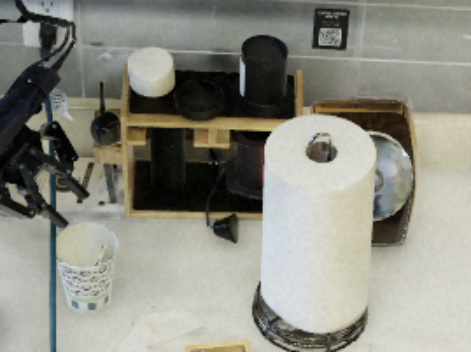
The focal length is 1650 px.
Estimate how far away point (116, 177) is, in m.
2.49
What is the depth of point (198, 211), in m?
2.46
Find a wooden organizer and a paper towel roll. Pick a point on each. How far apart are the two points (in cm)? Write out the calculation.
Wooden organizer: pixel (202, 177), depth ≈ 250.7 cm
Paper towel roll: pixel (312, 261), depth ≈ 218.2 cm
Gap across the image ≈ 23.7 cm
Depth gap = 250.7 − 218.2 = 32.5 cm
Straight-line distance = √(gap across the image² + depth gap²) = √(23.7² + 32.5²) = 40.2 cm
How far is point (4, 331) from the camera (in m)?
2.27
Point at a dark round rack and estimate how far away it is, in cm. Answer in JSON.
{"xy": [261, 305], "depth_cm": 232.2}
